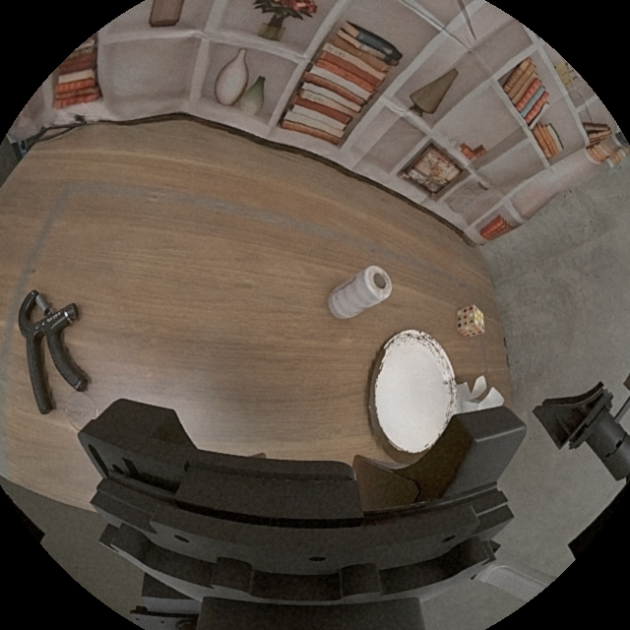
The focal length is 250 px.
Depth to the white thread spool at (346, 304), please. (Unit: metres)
0.35
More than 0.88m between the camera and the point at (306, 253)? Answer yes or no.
No.
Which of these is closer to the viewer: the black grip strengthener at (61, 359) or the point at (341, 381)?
black grip strengthener at (61, 359)
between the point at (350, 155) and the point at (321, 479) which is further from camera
point at (350, 155)
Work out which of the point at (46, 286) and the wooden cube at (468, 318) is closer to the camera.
point at (46, 286)
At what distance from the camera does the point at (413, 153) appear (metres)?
0.46
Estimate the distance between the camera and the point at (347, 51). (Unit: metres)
0.24
